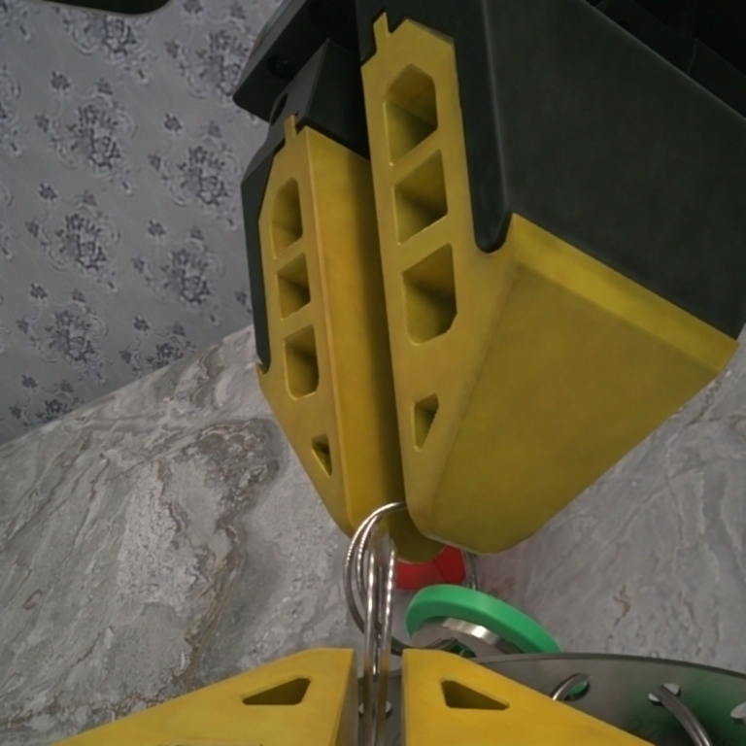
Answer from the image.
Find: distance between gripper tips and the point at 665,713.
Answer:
roughly 35 mm
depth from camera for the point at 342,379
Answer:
The point at 342,379 sits about 120 mm away.
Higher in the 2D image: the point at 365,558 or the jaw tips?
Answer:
The point at 365,558 is higher in the 2D image.
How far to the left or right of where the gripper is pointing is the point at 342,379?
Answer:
Roughly 6 mm to the left for the point at 342,379.
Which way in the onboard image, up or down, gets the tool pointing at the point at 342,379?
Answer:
It has to go up to point at the point at 342,379.
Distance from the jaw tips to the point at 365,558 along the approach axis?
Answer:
223 mm ahead.
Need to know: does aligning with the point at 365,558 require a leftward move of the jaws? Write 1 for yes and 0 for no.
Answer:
1
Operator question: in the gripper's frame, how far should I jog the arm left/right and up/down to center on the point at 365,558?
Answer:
To center the point at 365,558 on the tool axis, the gripper moves 14 mm to the left and 160 mm down.
